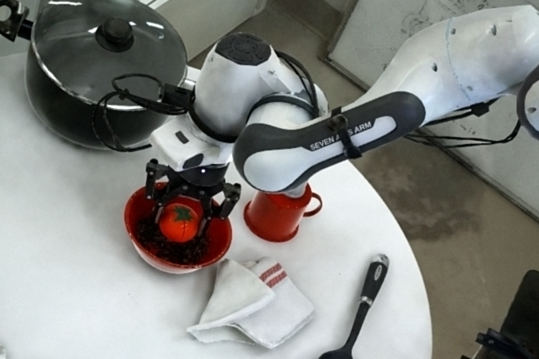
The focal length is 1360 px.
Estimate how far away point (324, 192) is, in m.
2.223
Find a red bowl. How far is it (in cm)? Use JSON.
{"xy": [139, 208], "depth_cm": 203.4}
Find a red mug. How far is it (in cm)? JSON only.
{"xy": [265, 210], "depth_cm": 208.2}
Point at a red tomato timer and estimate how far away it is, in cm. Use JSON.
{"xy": [179, 224], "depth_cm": 197.7}
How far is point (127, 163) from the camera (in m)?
2.120
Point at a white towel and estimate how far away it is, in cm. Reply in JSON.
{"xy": [248, 297], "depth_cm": 196.1}
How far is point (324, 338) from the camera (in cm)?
203.9
